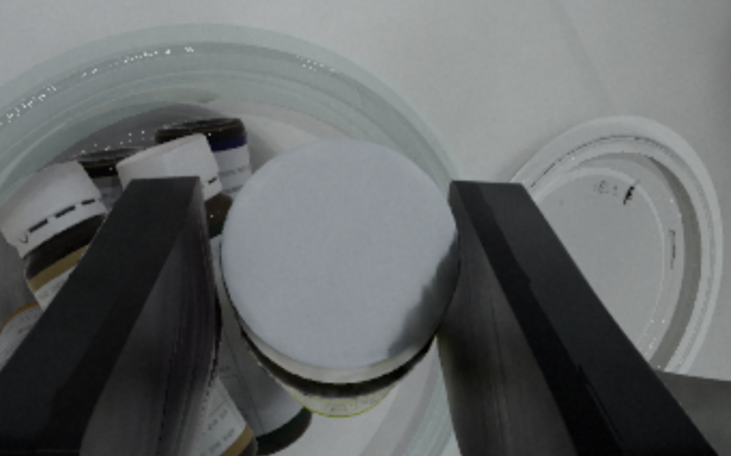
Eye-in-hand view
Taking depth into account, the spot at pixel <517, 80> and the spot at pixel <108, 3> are 14 centimeters apart.
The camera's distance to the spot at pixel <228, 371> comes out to 15 centimeters.
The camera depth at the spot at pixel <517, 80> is 23 centimeters.
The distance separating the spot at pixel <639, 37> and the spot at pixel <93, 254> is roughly 25 centimeters.
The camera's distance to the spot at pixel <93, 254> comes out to 5 centimeters.
